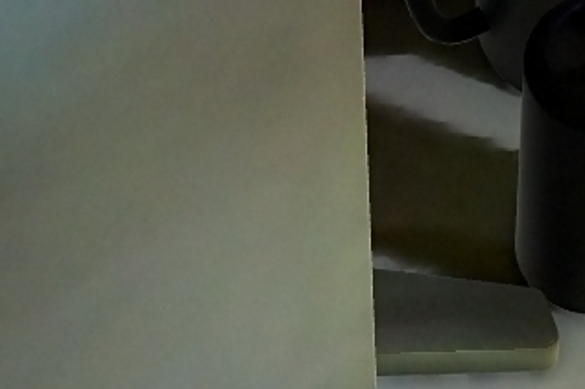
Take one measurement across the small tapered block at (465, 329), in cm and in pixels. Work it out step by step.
Actual span ≈ 4.8 cm
Edges: (464, 278), (467, 374)
Span in the image = √((467 − 464)² + (374 − 278)²) = 96 px
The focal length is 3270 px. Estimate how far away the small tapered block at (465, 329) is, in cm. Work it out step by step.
Depth = focal length × actual span ÷ span in the image = 3270 × 4.8 ÷ 96 = 163.5 cm
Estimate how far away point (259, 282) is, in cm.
102.4
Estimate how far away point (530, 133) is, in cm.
153.0
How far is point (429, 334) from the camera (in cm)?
161.6
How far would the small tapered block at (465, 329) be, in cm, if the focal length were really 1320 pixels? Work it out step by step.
Depth = focal length × actual span ÷ span in the image = 1320 × 4.8 ÷ 96 = 66.0 cm
